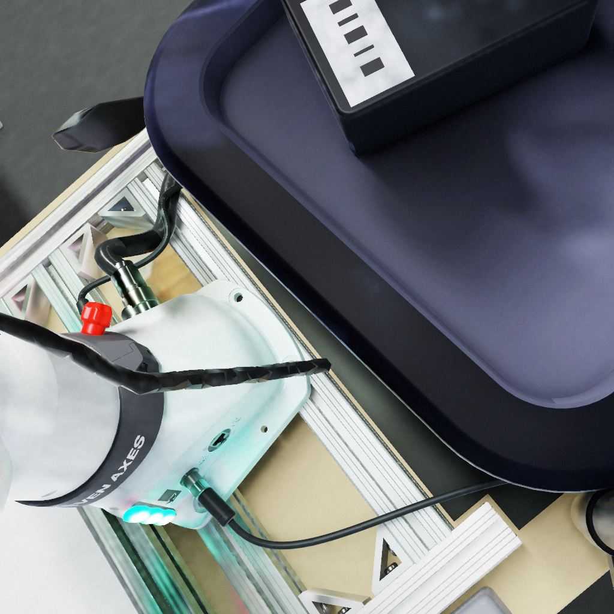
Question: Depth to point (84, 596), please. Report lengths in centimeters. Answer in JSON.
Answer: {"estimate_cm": 57.9}

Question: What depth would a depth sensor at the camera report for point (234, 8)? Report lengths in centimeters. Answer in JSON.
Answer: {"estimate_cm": 44.4}

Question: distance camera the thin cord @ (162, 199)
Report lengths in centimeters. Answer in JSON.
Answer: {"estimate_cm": 62.4}

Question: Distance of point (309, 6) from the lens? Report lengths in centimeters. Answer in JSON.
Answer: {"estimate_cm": 39.4}

